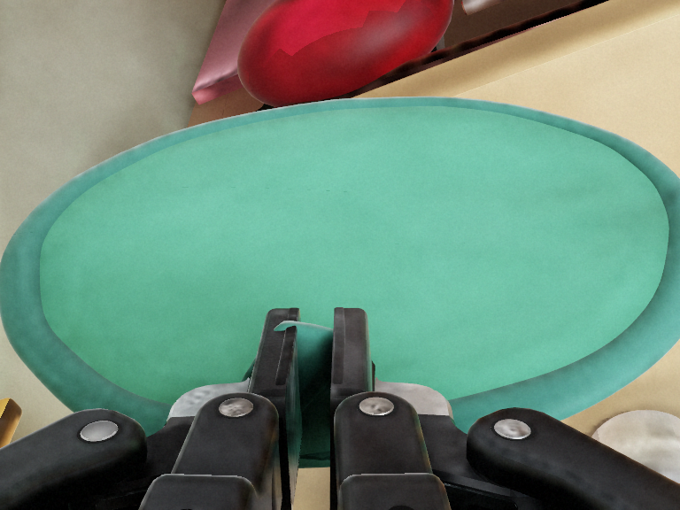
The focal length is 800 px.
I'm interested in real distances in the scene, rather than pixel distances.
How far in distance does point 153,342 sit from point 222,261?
36 millimetres

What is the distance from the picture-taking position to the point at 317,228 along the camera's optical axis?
0.754ft

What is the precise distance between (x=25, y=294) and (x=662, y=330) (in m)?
0.15

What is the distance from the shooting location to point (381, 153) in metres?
0.27

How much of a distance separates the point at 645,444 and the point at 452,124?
1.417 feet

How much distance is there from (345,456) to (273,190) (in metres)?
0.15

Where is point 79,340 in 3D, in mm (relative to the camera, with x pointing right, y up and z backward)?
(-62, -20, -190)

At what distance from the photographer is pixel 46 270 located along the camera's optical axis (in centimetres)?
21.6

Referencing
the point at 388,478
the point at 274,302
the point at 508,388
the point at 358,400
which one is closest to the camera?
the point at 388,478

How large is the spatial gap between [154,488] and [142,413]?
0.258 ft

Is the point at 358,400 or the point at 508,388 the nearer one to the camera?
the point at 358,400

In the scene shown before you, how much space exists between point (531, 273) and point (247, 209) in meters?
0.09

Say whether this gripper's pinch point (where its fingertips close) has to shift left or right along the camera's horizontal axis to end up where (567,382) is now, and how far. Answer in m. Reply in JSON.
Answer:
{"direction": "right", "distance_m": 0.052}

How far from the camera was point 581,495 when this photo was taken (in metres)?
0.10

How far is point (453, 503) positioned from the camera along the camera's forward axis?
0.353 ft

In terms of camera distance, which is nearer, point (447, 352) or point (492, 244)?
point (447, 352)

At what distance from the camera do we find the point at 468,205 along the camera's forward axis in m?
0.24

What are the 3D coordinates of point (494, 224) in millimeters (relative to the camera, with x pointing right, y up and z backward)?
(44, 9, -229)

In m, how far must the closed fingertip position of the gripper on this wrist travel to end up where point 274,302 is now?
0.04

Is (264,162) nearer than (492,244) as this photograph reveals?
No

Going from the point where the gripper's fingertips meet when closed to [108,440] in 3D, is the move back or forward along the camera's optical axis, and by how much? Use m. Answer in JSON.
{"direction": "back", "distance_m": 0.054}

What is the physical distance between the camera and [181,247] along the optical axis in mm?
222

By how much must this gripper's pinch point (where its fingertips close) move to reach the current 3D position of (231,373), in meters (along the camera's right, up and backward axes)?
(-0.019, -0.006, -0.016)

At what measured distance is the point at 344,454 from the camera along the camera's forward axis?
0.10 metres

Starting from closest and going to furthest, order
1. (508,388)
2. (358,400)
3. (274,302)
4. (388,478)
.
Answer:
(388,478)
(358,400)
(508,388)
(274,302)

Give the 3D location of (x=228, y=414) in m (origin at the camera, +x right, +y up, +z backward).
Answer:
(-0.016, -0.022, -0.112)

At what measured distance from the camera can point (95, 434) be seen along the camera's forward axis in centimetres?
10.8
